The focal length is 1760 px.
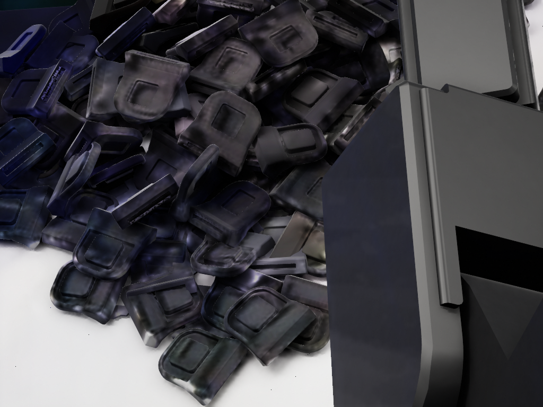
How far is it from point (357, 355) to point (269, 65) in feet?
1.474

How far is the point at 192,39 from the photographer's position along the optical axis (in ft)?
3.666

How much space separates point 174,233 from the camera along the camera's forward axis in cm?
108.9

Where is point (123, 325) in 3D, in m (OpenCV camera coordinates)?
(-0.090, 0.074, 1.061)

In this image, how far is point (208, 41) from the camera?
112.0cm

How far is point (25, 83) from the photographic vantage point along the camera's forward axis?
116.0cm

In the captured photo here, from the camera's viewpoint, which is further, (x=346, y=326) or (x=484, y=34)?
(x=484, y=34)

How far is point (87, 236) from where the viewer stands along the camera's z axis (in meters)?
1.086

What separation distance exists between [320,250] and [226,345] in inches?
3.32

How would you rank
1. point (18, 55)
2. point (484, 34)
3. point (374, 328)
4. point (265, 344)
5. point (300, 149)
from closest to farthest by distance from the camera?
point (374, 328)
point (484, 34)
point (265, 344)
point (300, 149)
point (18, 55)

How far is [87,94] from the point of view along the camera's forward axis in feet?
3.796

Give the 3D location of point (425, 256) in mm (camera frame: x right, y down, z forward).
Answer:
(60, 21, 686)

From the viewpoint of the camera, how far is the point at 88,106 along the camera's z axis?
113.1 centimetres

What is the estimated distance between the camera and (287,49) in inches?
43.80

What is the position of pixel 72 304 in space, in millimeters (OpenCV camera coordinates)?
(-120, 62, 1066)

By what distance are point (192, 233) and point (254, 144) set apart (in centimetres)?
6.9

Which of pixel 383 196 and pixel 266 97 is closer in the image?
pixel 383 196

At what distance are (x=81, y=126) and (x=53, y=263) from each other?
91mm

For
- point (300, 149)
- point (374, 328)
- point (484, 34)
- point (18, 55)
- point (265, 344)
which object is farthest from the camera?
point (18, 55)

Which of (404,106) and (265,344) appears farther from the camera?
(265,344)

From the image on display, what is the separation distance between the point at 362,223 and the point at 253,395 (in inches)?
11.70

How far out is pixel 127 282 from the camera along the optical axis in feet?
3.547

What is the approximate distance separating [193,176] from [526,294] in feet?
1.274
